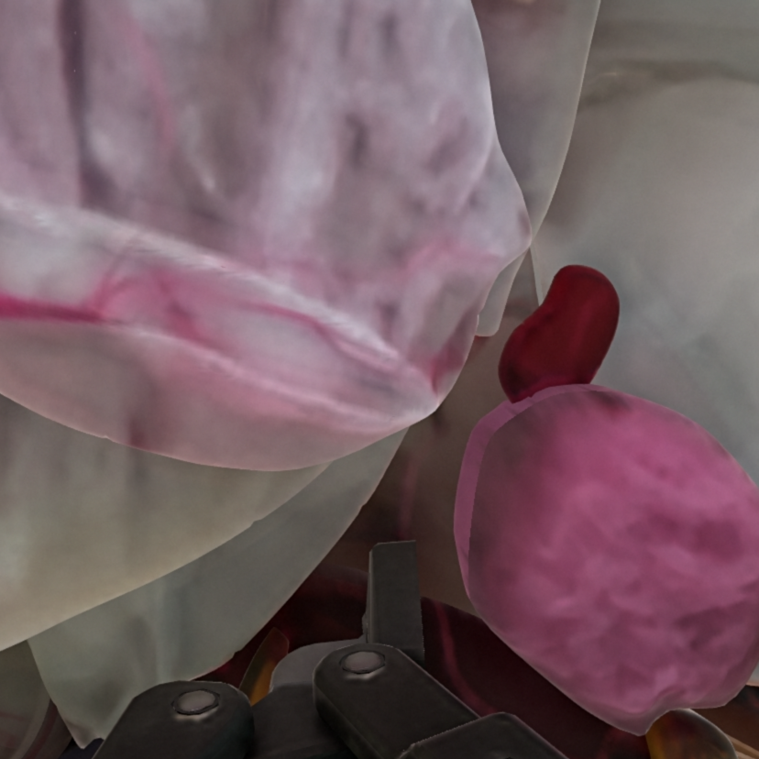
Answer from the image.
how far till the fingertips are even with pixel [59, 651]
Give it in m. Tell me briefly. 0.030 metres in the pointing direction.
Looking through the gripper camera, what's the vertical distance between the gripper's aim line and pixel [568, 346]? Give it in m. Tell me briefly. Approximately 0.031 metres up.
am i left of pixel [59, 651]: no
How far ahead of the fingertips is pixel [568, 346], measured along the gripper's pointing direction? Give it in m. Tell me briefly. Estimated 0.030 metres.
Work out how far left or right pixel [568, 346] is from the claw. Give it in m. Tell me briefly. Looks like 0.004 metres left.
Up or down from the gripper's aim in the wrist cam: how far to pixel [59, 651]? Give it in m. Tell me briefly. About 0.030 metres down.
